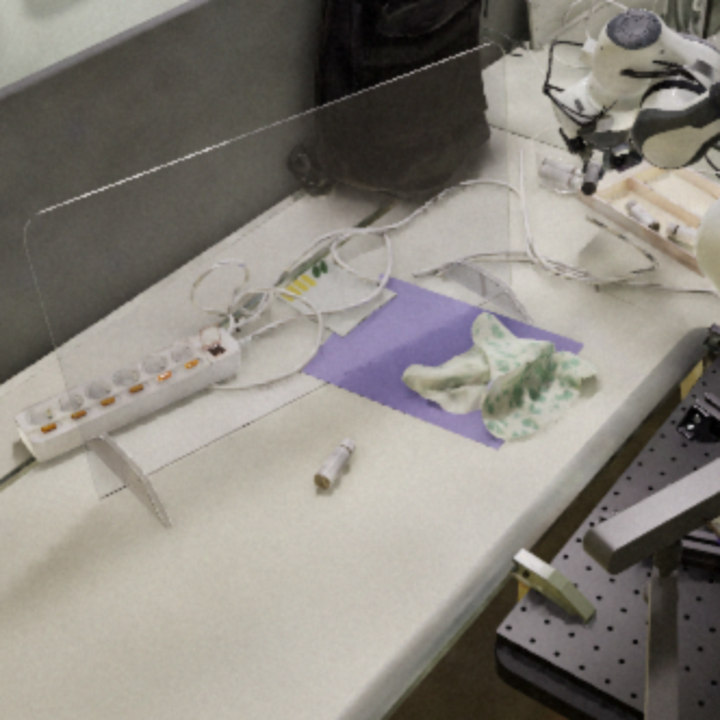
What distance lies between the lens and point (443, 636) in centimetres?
135.9

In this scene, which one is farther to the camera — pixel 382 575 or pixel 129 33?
pixel 129 33

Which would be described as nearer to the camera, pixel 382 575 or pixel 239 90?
pixel 382 575

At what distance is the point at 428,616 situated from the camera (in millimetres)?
1373

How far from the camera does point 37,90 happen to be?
1.58m

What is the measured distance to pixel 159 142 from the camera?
5.894ft

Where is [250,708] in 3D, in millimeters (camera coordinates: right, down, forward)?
(-115, 367, 1292)

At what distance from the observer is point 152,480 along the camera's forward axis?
156.5 cm

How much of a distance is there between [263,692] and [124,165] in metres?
0.81

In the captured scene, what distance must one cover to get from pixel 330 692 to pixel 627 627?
32.4 cm

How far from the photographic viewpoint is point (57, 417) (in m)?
1.61

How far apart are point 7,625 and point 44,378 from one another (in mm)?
438

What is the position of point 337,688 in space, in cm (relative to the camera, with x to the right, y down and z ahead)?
(-2.4, 35.1, 130.5)

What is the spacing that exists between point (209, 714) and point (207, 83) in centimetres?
95.6

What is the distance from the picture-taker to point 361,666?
1325mm

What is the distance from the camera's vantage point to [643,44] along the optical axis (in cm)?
154.3

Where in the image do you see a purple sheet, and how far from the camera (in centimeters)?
(443, 339), 175.9 centimeters

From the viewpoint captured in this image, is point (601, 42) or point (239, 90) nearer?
point (601, 42)

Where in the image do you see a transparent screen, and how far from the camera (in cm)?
(313, 202), 154.0 cm
